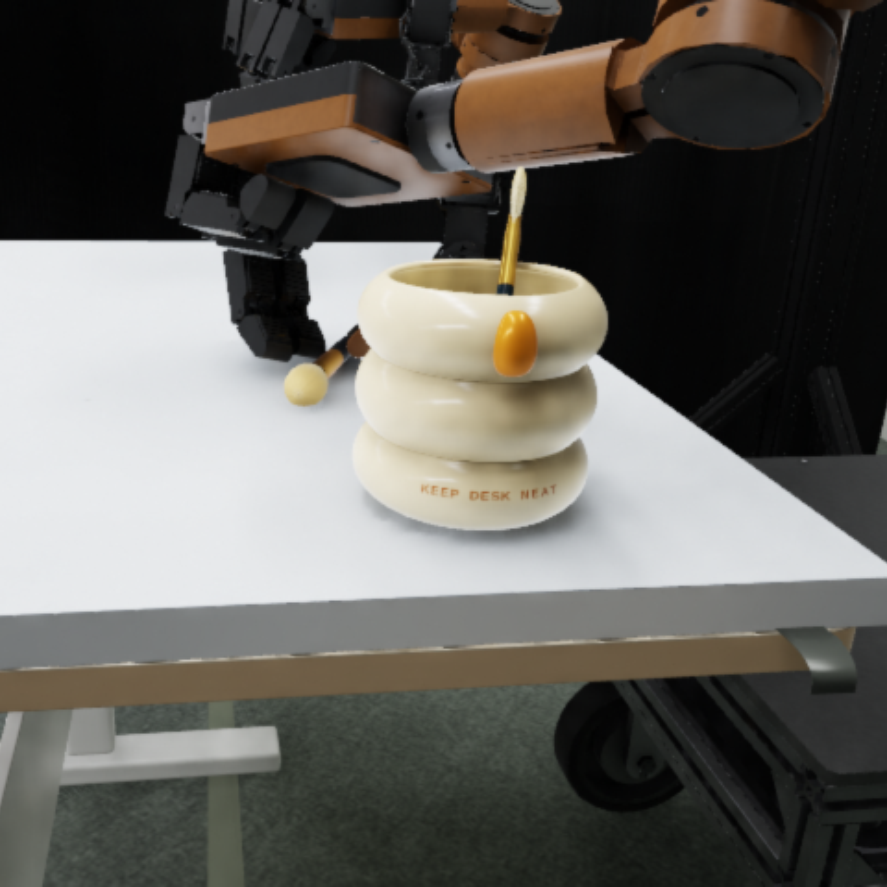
Q1. narrower than 0.07 metres, the cream ribbed container? Write 1 for yes and 0 for no.
A1. 0

Q2. camera to the cream ribbed container distance pls
A rough figure will do.
A2. 0.39 metres.

